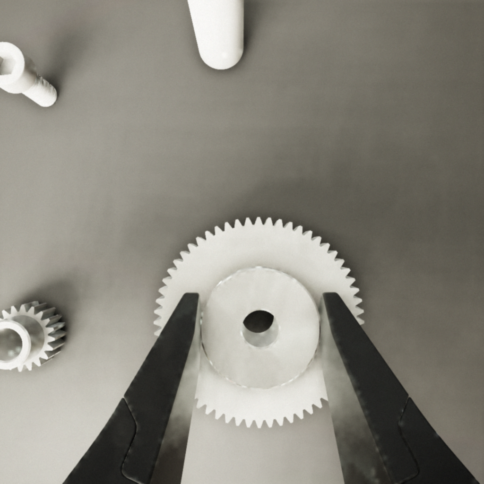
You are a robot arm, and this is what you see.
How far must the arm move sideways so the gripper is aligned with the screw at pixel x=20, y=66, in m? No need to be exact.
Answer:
0.07 metres left
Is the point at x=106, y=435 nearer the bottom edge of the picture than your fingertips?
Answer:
yes
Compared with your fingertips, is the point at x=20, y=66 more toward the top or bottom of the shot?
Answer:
top
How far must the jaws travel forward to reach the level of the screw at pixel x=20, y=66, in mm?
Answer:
54 millimetres
